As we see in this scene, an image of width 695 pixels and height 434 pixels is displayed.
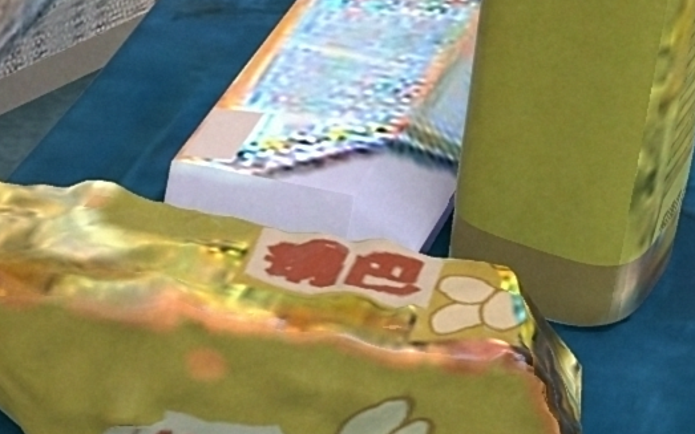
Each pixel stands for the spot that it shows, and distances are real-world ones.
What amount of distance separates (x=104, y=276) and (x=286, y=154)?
11.7cm

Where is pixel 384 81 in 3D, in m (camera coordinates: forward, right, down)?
(0.786, 0.012, -0.042)

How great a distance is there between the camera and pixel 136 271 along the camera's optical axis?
25.89 inches

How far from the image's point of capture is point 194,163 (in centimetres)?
75.0

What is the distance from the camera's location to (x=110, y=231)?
67.0 centimetres

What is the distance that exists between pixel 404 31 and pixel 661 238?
4.74 inches

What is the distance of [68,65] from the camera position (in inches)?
82.00

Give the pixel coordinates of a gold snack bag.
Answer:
[124, 340]

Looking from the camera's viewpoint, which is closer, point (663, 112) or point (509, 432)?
point (509, 432)

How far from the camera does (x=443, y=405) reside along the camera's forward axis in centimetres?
65.0

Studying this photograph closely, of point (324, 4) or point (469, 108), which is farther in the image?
point (324, 4)

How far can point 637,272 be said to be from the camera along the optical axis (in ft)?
2.397

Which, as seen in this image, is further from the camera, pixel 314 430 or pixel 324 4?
pixel 324 4

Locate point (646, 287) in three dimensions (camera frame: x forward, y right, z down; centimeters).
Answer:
(74.4, 8.8, 2.1)

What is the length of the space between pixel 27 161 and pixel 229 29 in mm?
103

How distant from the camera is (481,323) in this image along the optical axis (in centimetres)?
65.1

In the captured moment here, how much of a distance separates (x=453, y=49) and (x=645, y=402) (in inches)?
5.78

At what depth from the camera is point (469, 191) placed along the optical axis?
2.394 ft
